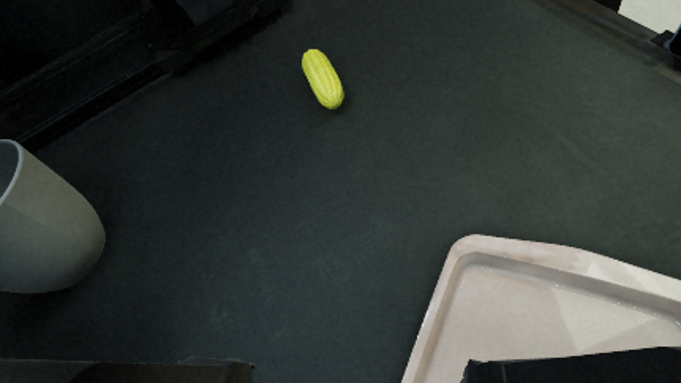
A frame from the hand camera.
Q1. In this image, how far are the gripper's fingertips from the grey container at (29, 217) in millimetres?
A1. Approx. 330 millimetres

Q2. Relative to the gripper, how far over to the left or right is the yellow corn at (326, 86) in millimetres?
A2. 22 millimetres left

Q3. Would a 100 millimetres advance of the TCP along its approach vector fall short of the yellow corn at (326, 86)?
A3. Yes

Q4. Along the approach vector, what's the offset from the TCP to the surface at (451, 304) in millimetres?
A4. Approx. 144 millimetres

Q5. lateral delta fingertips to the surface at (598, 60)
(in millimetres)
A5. 211 millimetres right

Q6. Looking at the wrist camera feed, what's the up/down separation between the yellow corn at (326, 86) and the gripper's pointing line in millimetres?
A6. 178 millimetres up

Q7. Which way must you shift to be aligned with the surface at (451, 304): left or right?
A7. Right

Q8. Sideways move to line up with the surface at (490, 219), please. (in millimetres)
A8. 104 millimetres right

